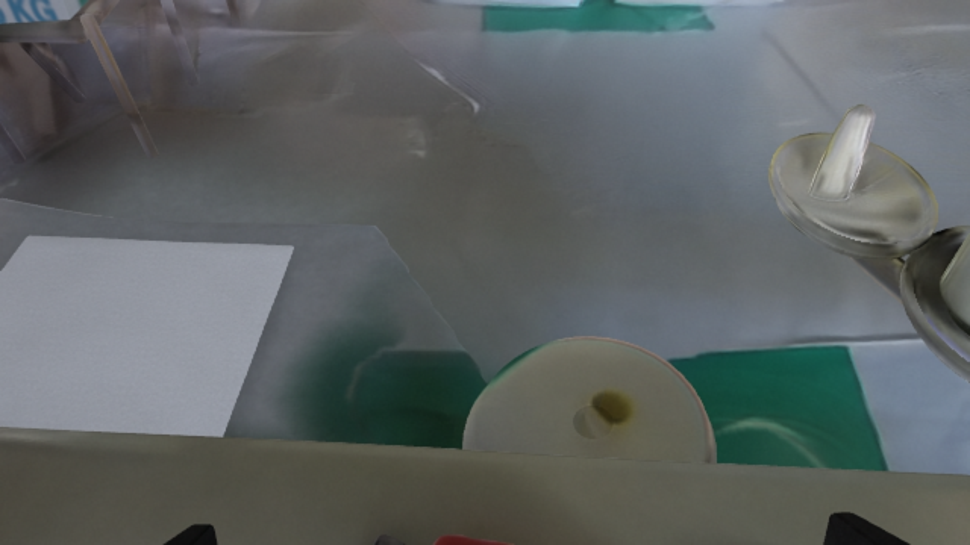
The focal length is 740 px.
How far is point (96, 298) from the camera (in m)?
1.077
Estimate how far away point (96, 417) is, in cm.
92.8
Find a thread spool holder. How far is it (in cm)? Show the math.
Position in the image: (834, 164)
Edge pixels: (826, 201), (862, 104)
Span in the image = √((862 - 826)² + (201 - 104)²) = 103 px
True span ≈ 6.4 cm
Distance = focal length × true span / span in the image = 740 × 6.4 / 103 = 46.0 cm
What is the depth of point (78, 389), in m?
0.960
